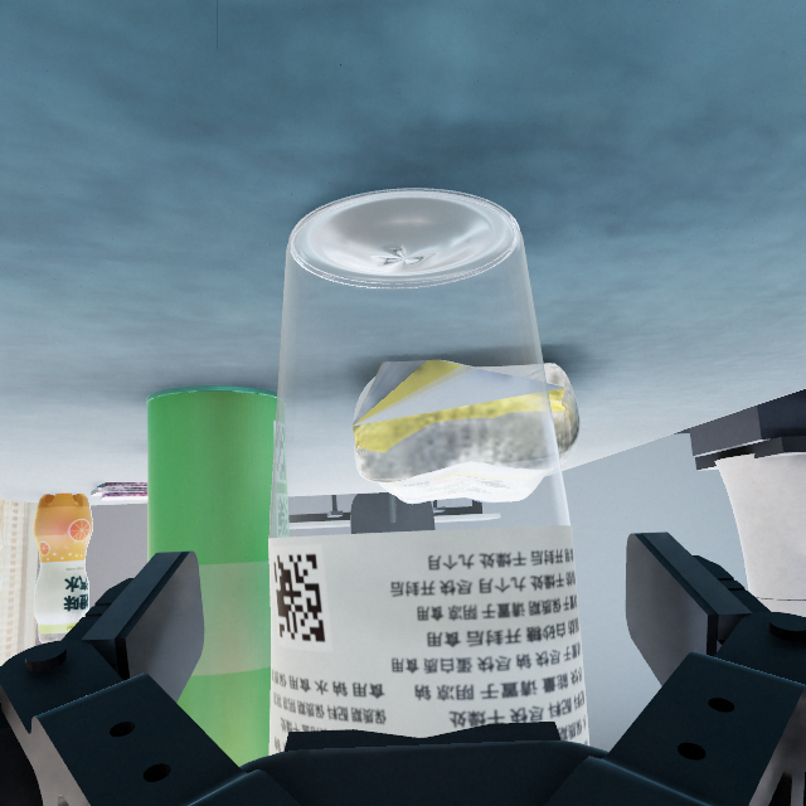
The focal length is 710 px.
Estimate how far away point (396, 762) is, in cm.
7.5
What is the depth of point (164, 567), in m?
0.130
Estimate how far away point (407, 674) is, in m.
0.123
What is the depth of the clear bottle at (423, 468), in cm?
14.1
